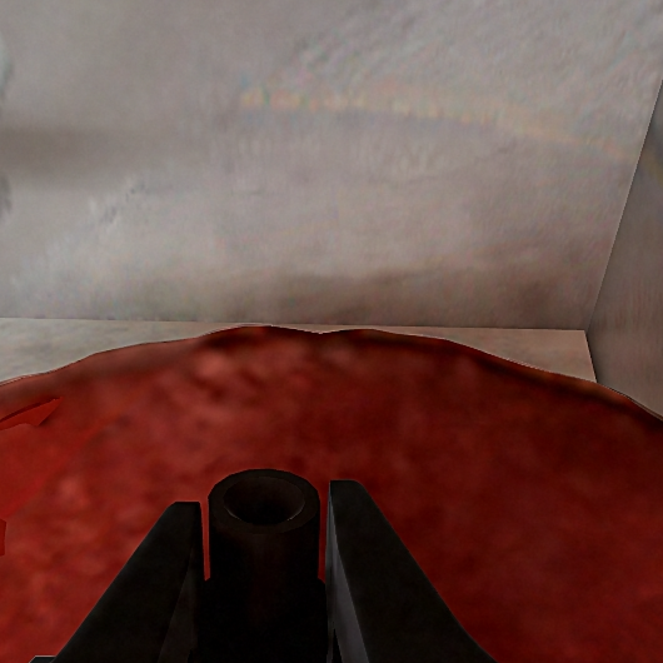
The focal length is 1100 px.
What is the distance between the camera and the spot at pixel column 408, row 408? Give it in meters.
0.272 m

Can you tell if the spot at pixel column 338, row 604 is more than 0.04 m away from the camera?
yes

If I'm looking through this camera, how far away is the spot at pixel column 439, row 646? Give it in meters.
0.076 m

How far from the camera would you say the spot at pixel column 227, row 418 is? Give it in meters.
0.273 m

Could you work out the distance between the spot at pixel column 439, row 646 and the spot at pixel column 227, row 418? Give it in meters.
0.200 m

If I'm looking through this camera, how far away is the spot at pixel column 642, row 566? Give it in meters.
0.269 m

